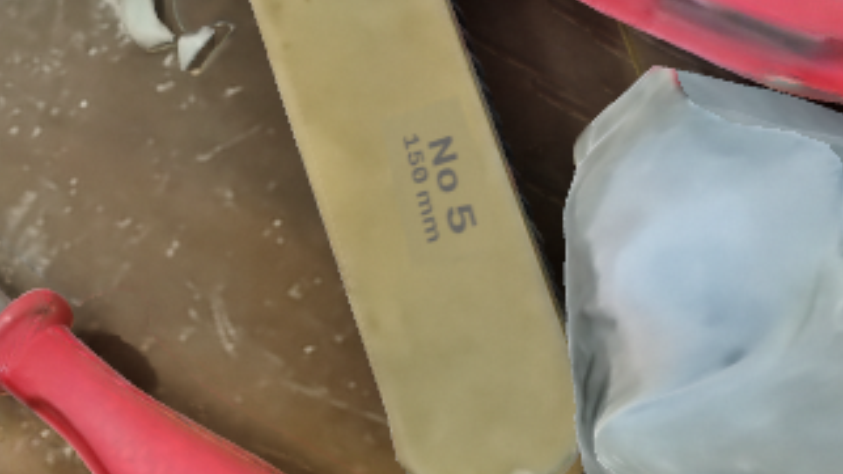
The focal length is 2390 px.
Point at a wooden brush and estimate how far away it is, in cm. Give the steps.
Position in the image: (469, 425)
Opposite edges: (330, 239), (520, 178)
Span in pixels = √((520 - 330)² + (239 - 178)²) = 200 px
Actual span ≈ 4.2 cm
Depth = focal length · actual span / span in pixels = 2390 · 4.2 / 200 = 50.2 cm
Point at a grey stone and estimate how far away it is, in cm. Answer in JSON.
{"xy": [729, 360], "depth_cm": 43.2}
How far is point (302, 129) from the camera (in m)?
0.499
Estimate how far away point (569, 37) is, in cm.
53.5
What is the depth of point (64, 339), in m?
0.506
